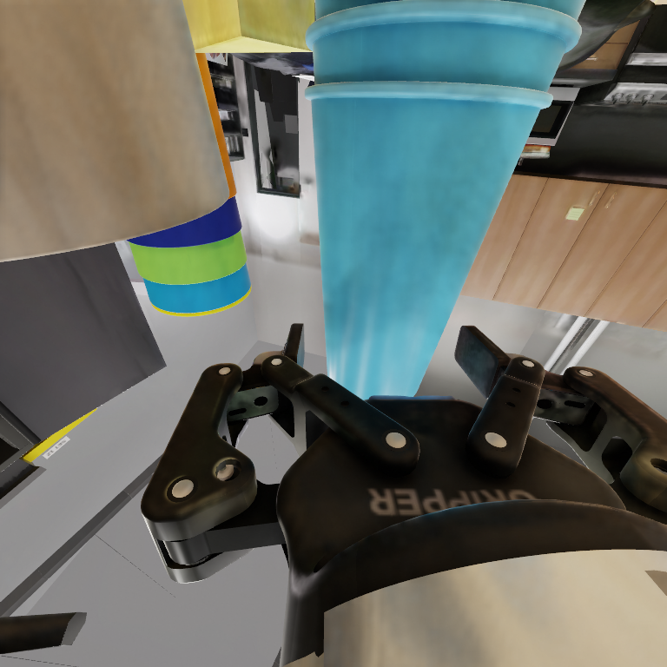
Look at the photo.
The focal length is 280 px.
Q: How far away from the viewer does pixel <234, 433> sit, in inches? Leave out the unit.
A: 4.2
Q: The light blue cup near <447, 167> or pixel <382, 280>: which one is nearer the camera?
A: light blue cup near <447, 167>
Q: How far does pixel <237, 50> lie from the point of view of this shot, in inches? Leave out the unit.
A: 6.4
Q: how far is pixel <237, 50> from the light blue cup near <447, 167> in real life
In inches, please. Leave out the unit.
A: 6.7
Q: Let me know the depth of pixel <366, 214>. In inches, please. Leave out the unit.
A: 3.5
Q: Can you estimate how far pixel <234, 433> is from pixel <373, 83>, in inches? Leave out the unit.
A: 4.5
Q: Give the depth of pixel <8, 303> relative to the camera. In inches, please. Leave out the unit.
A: 25.8
